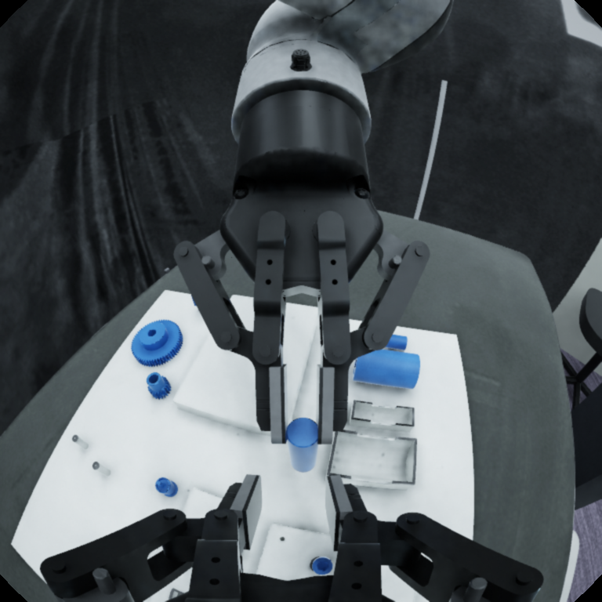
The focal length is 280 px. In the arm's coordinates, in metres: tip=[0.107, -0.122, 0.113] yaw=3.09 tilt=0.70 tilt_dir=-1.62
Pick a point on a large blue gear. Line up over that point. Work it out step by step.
Large blue gear: pixel (147, 340)
Going straight down, the gripper lands at: (296, 511)
Offset right in the image ≈ -0.159 m
Offset up in the image ≈ 0.149 m
Image right, in the arm's axes = (cos(yaw), sin(yaw)) = (cos(3.09), sin(3.09)) = (-0.999, 0.052)
Image up, in the arm's axes = (-sin(yaw), cos(yaw)) = (-0.052, -0.999)
Move = offset right × image right + offset up × image up = -0.159 × (-0.999, 0.052) + 0.149 × (-0.052, -0.999) = (0.151, -0.157) m
Target = tip + move = (0.107, -0.122) + (0.151, -0.157) = (0.258, -0.279) m
Distance to move = √(0.151² + (-0.157)²) = 0.218 m
Lined up before the move (within 0.02 m)? 0.218 ≥ 0.02, so no
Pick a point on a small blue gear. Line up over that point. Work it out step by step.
Small blue gear: pixel (160, 387)
Going straight down, the gripper lands at: (296, 511)
Offset right in the image ≈ -0.128 m
Offset up in the image ≈ 0.098 m
Image right, in the arm's axes = (cos(yaw), sin(yaw)) = (cos(3.09), sin(3.09)) = (-0.999, 0.052)
Image up, in the arm's axes = (-sin(yaw), cos(yaw)) = (-0.052, -0.999)
Move = offset right × image right + offset up × image up = -0.128 × (-0.999, 0.052) + 0.098 × (-0.052, -0.999) = (0.123, -0.105) m
Target = tip + move = (0.107, -0.122) + (0.123, -0.105) = (0.230, -0.227) m
Distance to move = √(0.123² + (-0.105)²) = 0.162 m
Lined up before the move (within 0.02 m)? 0.162 ≥ 0.02, so no
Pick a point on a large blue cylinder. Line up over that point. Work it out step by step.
Large blue cylinder: pixel (395, 368)
Going straight down, the gripper lands at: (296, 511)
Offset right in the image ≈ 0.085 m
Offset up in the image ≈ 0.111 m
Image right, in the arm's axes = (cos(yaw), sin(yaw)) = (cos(3.09), sin(3.09)) = (-0.999, 0.052)
Image up, in the arm's axes = (-sin(yaw), cos(yaw)) = (-0.052, -0.999)
Move = offset right × image right + offset up × image up = 0.085 × (-0.999, 0.052) + 0.111 × (-0.052, -0.999) = (-0.091, -0.106) m
Target = tip + move = (0.107, -0.122) + (-0.091, -0.106) = (0.016, -0.228) m
Distance to move = √((-0.091)² + (-0.106)²) = 0.140 m
Lined up before the move (within 0.02 m)? 0.140 ≥ 0.02, so no
